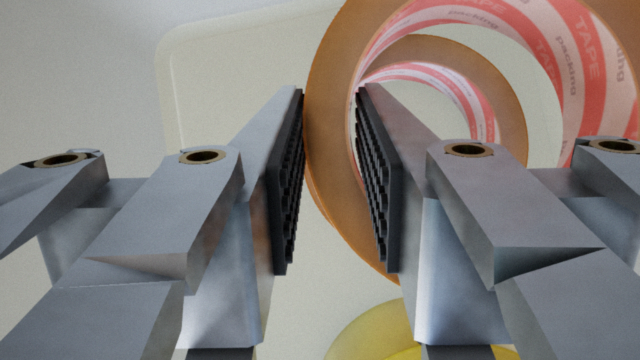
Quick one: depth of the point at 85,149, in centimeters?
5.8 centimeters
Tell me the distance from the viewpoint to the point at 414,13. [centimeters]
12.2 centimeters
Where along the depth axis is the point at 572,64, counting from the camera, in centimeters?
13.0 centimeters
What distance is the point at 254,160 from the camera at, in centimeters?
6.6 centimeters
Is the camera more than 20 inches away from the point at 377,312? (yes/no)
no
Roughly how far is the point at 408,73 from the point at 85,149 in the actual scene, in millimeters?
173 millimeters
